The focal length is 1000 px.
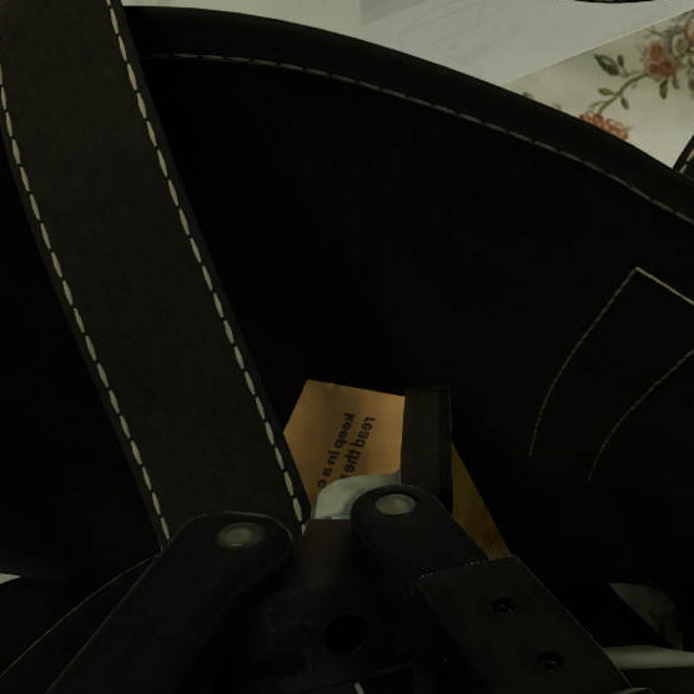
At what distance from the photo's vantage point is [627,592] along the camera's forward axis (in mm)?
454

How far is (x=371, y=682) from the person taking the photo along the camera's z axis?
12.3cm

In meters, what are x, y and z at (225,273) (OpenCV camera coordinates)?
(-0.032, -0.019, 0.272)

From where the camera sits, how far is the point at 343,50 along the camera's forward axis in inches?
7.34

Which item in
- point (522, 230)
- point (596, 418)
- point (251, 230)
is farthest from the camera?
point (596, 418)

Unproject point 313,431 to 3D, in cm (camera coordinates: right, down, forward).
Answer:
(-0.8, 2.2, 26.3)

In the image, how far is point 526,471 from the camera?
1.132ft

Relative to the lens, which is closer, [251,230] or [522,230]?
[522,230]

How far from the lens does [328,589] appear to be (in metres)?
0.117

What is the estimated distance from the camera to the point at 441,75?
0.184 meters

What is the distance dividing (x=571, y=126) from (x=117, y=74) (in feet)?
0.261

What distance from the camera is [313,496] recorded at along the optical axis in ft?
0.824

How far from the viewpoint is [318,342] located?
0.981 ft

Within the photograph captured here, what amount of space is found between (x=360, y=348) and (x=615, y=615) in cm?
23.1

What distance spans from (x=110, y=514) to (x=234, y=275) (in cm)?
15.9

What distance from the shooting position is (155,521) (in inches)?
7.31

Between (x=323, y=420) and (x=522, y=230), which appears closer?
(x=522, y=230)

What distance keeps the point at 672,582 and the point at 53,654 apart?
0.302m

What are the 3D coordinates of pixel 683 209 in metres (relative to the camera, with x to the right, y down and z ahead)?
(0.064, -0.026, 0.186)

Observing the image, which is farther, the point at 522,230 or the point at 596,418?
the point at 596,418

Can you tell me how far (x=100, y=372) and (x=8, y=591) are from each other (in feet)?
1.065

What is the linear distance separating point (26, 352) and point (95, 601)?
4.44 inches

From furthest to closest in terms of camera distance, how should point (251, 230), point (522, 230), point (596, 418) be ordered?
point (596, 418)
point (251, 230)
point (522, 230)
